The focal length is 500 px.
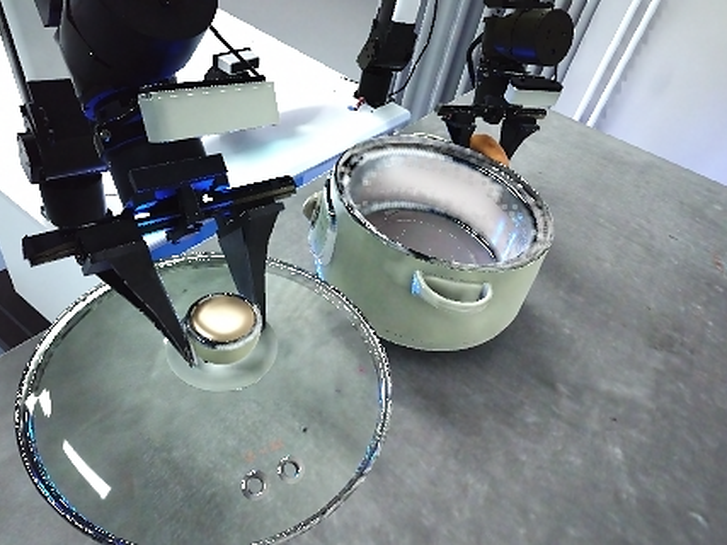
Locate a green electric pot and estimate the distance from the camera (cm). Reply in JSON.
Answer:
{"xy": [426, 201], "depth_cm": 64.9}

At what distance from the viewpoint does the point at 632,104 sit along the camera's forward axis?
1651mm

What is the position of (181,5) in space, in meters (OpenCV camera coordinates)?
(-0.088, -0.129, 0.244)

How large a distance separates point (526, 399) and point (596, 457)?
0.267ft

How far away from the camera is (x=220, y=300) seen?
1.032ft

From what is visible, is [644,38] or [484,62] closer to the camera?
[484,62]

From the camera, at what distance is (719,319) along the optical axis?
68.7 centimetres

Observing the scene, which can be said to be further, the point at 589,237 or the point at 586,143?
the point at 586,143

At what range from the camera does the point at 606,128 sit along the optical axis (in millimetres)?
1728

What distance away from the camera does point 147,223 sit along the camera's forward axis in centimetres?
29.3

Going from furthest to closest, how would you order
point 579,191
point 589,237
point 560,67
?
1. point 560,67
2. point 579,191
3. point 589,237

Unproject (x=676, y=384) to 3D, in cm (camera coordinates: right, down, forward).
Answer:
(36.3, 12.9, 57.6)

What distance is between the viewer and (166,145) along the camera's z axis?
0.937 feet

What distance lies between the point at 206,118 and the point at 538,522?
40.4cm

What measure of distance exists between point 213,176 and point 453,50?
1.80 meters

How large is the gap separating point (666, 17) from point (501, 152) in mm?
1223

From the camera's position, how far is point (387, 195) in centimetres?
63.1

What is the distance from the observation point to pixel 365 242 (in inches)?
18.14
